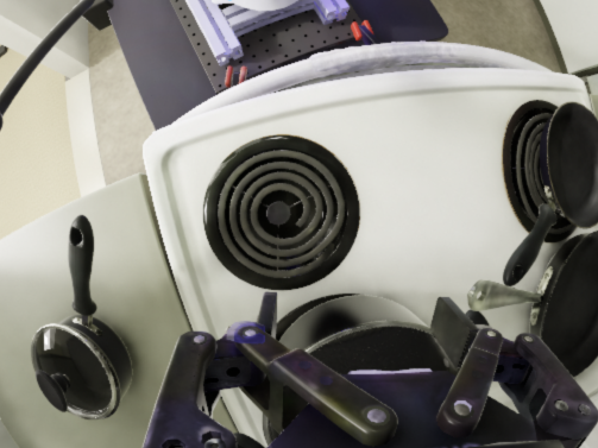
Along the camera's viewing axis, point x=233, y=213 is 35.5 centimetres out.
Measured along the approach axis, the fingertips are short of the small round cookware seen at x=65, y=373 by 8.3 centimetres.
For the fingers to line up with the small round cookware seen at x=65, y=373, the hand should shift 33.4 centimetres to the left.
Getting the TCP in line with point x=233, y=213 takes 10.9 centimetres to the left and 1.0 centimetres up.
